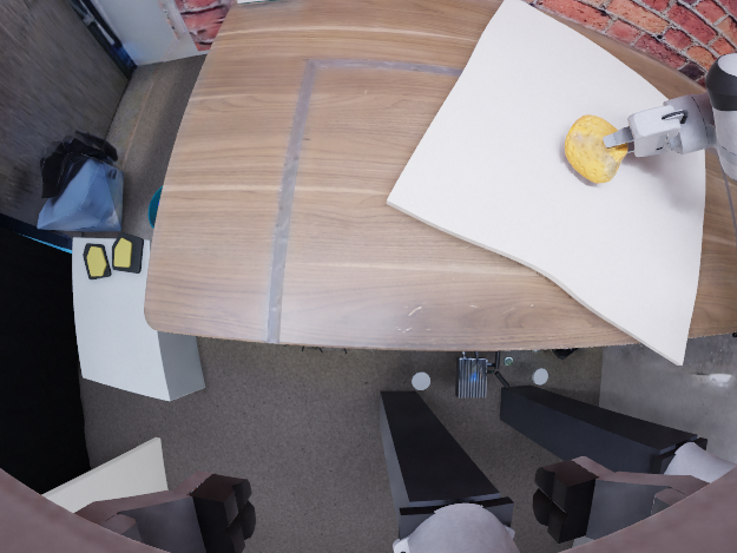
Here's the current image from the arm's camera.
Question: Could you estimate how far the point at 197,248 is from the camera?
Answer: Judging by eye, the point at 197,248 is 46 centimetres from the camera.

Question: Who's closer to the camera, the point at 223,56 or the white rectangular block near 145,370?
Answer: Between the white rectangular block near 145,370 and the point at 223,56, the nearer to the camera turns out to be the point at 223,56.

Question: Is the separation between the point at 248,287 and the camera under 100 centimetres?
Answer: Yes

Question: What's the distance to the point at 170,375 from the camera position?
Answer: The image puts the point at 170,375 at a depth of 102 centimetres.

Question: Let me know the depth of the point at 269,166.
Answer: The distance from the camera to the point at 269,166 is 48 centimetres.

